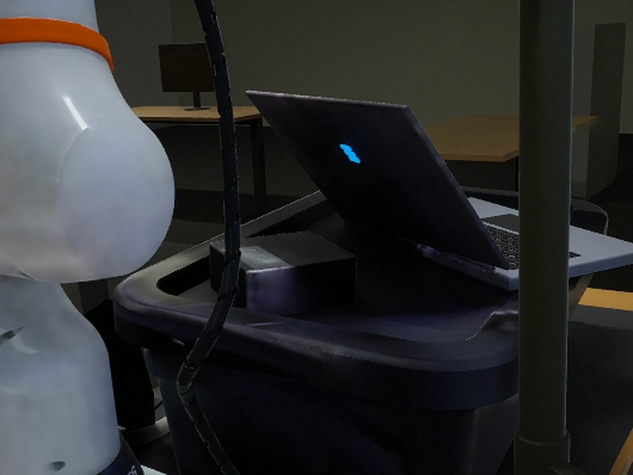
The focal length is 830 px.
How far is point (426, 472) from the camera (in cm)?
70.2
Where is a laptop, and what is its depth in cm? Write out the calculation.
Pixel: (406, 178)
Endpoints: (303, 95), (507, 291)
Apparent size = sqrt((507 - 303)**2 + (291 - 95)**2) = 283 px
Physical size ~ 29.2 cm
Depth = focal length * physical size / apparent size = 830 * 29.2 / 283 = 85.6 cm
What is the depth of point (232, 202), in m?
0.56
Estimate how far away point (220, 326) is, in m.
0.56
